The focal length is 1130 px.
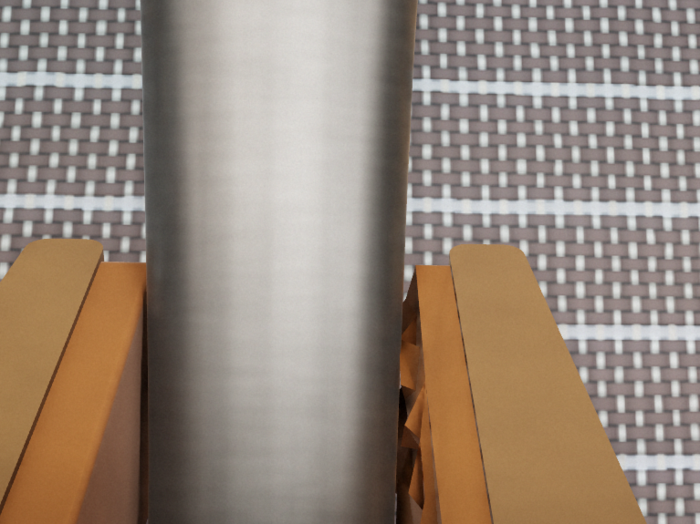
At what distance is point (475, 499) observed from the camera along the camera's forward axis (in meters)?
0.047

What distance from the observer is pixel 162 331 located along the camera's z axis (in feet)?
0.194

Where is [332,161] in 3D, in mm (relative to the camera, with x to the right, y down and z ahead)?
(-1, -5, 59)

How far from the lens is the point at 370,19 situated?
0.198ft

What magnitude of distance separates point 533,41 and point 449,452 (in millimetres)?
76

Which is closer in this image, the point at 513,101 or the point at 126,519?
the point at 126,519

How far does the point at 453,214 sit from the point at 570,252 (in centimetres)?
1.2

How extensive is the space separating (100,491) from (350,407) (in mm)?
14

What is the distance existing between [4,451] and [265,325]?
15 mm

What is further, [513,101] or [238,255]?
[513,101]

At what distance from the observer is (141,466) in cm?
6.1

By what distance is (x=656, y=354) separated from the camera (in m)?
0.112

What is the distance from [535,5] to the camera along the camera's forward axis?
0.388 ft

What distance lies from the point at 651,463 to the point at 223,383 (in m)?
0.065

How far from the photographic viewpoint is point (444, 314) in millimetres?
60

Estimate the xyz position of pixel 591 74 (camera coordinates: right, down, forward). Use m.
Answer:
(0.025, -0.020, 0.117)

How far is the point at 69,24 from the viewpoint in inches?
4.60

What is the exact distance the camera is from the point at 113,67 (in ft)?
0.381

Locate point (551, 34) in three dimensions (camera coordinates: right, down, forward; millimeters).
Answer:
(21, -24, 118)
